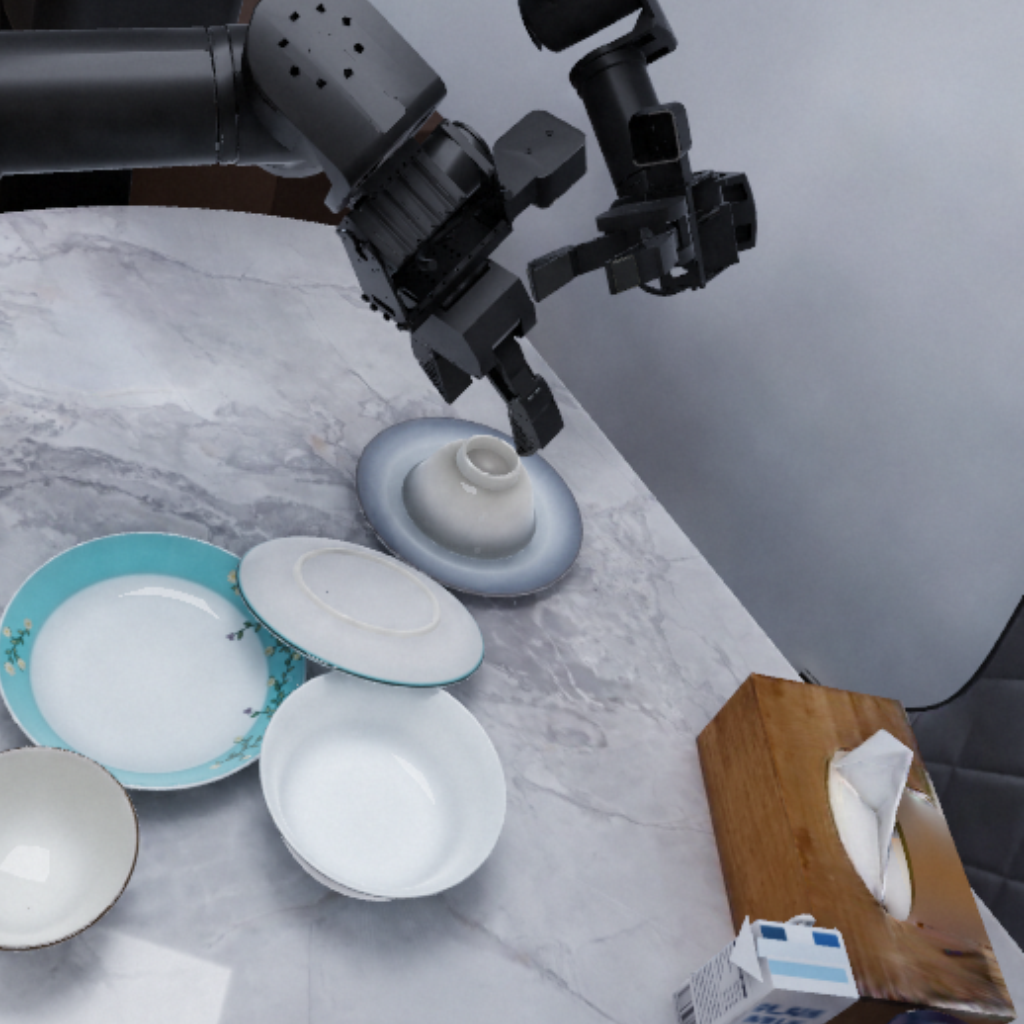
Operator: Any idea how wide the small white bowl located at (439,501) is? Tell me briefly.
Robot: 102 mm, roughly.
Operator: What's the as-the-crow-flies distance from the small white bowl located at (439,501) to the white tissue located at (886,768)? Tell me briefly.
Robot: About 374 mm, straight-line.
